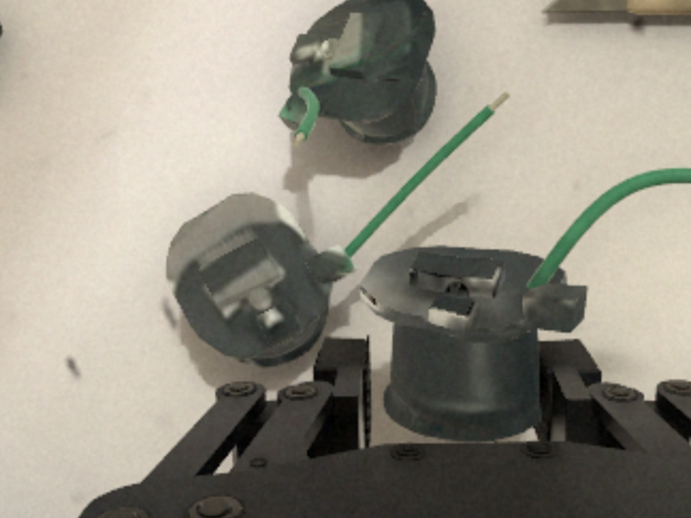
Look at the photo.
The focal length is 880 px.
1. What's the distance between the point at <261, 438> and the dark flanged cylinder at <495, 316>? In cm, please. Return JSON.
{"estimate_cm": 4.4}
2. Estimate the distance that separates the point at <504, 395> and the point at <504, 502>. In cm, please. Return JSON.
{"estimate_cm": 5.2}
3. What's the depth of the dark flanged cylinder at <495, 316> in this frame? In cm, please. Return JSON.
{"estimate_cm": 14.2}
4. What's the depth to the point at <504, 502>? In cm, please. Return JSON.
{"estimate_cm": 9.8}
